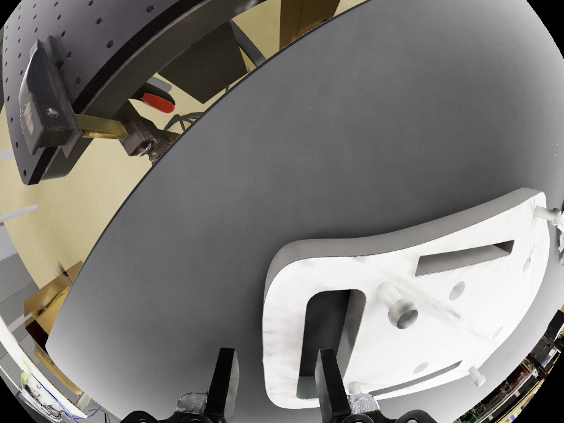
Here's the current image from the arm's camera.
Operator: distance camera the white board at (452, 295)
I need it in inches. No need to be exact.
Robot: About 4 in from the camera.
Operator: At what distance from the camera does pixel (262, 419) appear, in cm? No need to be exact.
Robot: Approximately 15 cm.
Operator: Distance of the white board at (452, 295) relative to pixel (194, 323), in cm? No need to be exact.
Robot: 16 cm or so.
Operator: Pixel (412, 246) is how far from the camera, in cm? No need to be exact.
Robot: Around 9 cm.
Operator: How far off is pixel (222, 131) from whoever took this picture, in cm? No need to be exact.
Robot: 9 cm from the camera.
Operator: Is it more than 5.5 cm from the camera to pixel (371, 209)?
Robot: Yes
